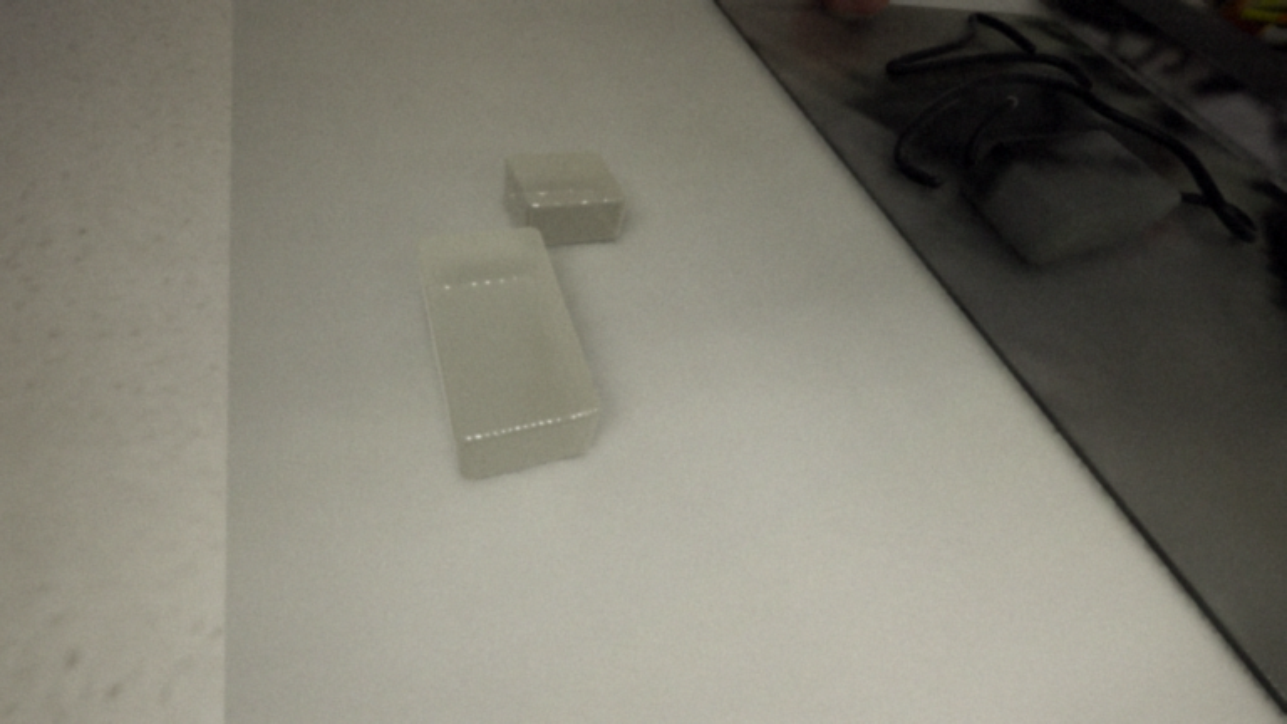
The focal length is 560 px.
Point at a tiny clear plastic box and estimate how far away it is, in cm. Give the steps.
Location: (589, 198)
Opposite edges: (504, 199), (626, 195)
Size in the image = √((626 − 504)² + (199 − 195)²) = 122 px
Actual size ≈ 4.2 cm
Distance = focal length × actual size / size in the image = 560 × 4.2 / 122 = 19.3 cm
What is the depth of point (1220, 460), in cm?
19.6
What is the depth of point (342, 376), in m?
0.146
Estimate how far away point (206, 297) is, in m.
0.150
